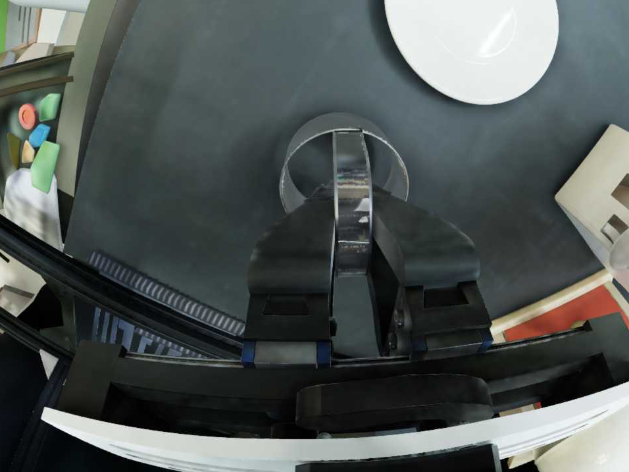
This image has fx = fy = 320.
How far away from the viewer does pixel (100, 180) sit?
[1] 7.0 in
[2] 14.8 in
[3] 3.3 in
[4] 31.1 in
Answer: 1
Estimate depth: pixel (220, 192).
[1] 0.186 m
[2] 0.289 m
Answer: 1
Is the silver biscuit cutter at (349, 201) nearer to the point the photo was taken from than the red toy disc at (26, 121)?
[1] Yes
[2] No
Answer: 1
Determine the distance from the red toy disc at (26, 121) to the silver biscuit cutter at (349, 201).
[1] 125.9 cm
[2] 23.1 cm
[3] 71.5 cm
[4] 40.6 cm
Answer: 4
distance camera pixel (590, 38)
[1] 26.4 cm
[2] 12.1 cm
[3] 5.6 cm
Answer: 2
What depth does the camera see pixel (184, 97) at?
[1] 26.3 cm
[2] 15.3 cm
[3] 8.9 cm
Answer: 2
